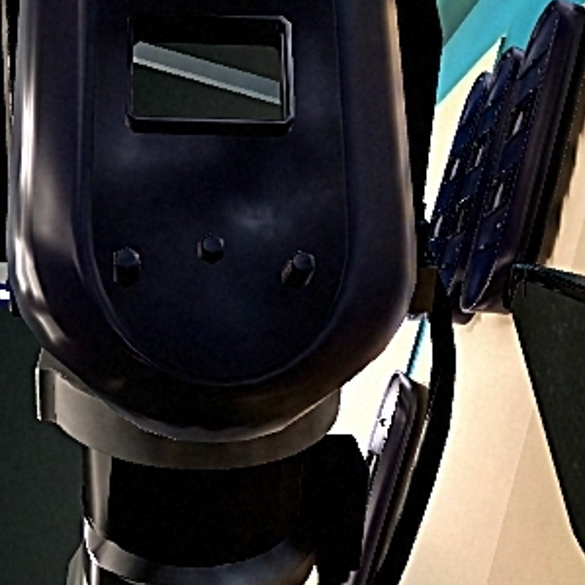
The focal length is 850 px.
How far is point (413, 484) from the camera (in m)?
0.20
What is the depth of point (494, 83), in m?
0.48
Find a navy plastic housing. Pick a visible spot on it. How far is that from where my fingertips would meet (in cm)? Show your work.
Where the fingertips would meet: pixel (213, 278), depth ≈ 10.3 cm
Navy plastic housing: pixel (533, 96), depth ≈ 38.6 cm
Ahead = object depth − fingertip depth = 38.6 − 10.3 = 28.3 cm
Right of the fingertips ≈ 15.3 cm
Down from the fingertips ≈ -8.7 cm
Total distance = √(ahead² + right² + down²) = √(28.3² + 15.3² + (-8.7)²) = 33.3 cm
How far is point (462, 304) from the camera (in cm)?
39.6
